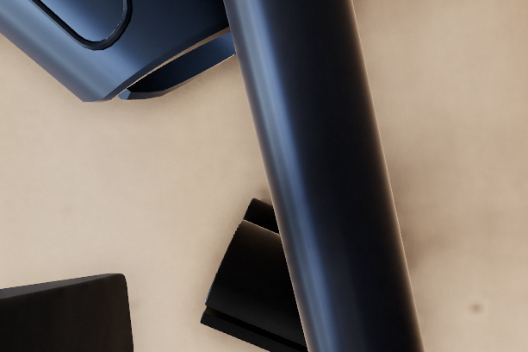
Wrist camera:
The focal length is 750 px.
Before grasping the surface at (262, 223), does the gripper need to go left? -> yep
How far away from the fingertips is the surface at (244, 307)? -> 2.2 cm
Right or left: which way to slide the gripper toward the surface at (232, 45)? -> left
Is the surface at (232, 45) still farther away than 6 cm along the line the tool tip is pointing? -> nope
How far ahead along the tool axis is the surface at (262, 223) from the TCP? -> 2.2 cm
